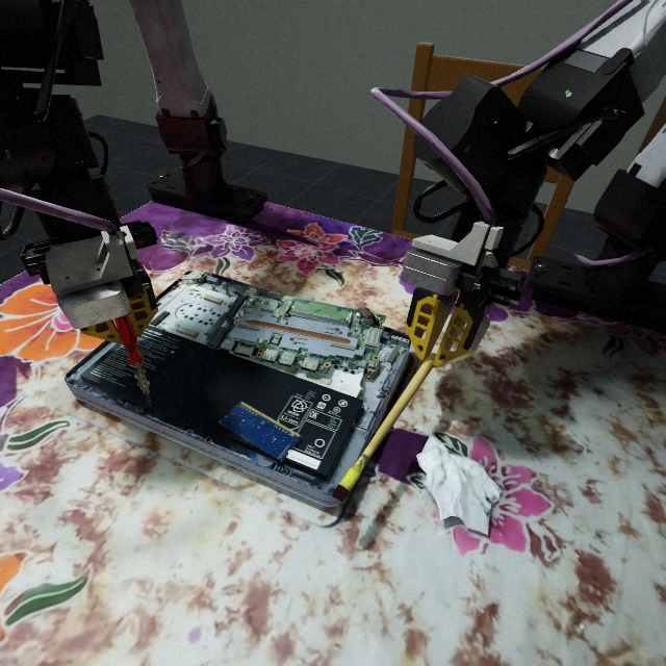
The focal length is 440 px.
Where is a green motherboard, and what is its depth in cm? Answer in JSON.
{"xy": [339, 317], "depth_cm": 50.0}
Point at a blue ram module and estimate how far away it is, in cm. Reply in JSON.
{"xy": [245, 421], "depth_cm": 39.0}
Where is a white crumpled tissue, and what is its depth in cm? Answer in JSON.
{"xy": [461, 495], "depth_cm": 37.1}
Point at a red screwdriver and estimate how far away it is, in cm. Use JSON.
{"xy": [135, 355], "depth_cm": 39.6}
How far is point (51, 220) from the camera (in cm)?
34.1
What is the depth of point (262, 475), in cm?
37.6
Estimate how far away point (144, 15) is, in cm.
50.0
